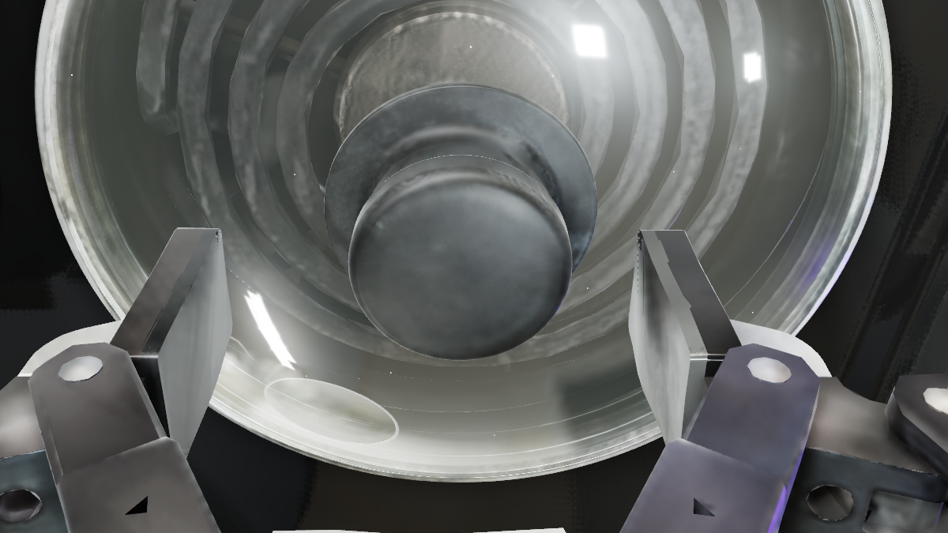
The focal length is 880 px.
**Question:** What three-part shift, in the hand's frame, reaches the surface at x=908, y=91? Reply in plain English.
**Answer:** Estimate: 11.6 centimetres to the right, 0.9 centimetres up and 6.5 centimetres forward.

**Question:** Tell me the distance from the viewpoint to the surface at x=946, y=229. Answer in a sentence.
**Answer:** I'd say 22.4 centimetres.

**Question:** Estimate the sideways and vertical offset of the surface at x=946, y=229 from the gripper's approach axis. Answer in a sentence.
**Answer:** Aligning the claw with the surface at x=946, y=229 in the tool frame takes 13.0 centimetres to the right and 2.5 centimetres down.

